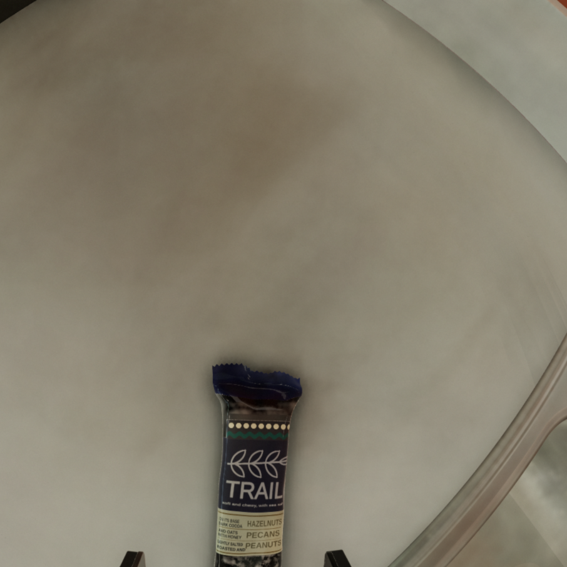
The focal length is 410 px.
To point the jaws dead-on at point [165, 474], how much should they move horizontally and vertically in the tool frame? 3.6 cm left, 2.1 cm up.
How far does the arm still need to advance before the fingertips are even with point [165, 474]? About 5.4 cm.
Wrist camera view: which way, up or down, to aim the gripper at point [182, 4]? Up.
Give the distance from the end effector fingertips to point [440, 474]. About 13.3 cm.
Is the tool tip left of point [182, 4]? No.
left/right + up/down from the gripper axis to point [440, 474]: 12.0 cm right, 1.2 cm up.
